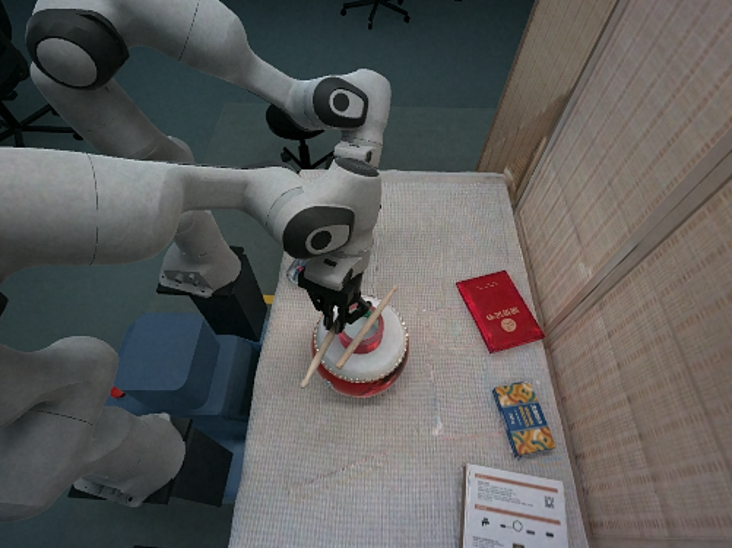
(1) Hey, which is nearer the camera, the wooden drumstick located at [319, 358] or the red certificate booklet located at [501, 326]? Reply in plain English.
Solution: The wooden drumstick is closest.
(2) Depth estimate for the red tape roll located at [374, 344], please. Reply in plain English.
Solution: It's roughly 85.3 cm from the lens.
(3) Not the pixel distance, the real one: how far is the red tape roll located at [374, 344] from the red certificate booklet located at [501, 326]? Reply in plain English.
Solution: Close to 39.1 cm.
